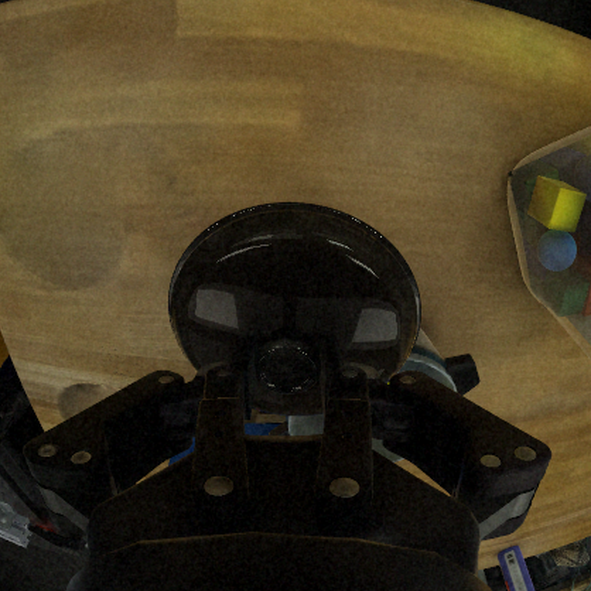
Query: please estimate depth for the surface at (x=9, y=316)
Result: 30.0 cm
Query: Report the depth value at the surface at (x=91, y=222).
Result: 25.6 cm
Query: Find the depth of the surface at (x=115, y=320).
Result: 30.0 cm
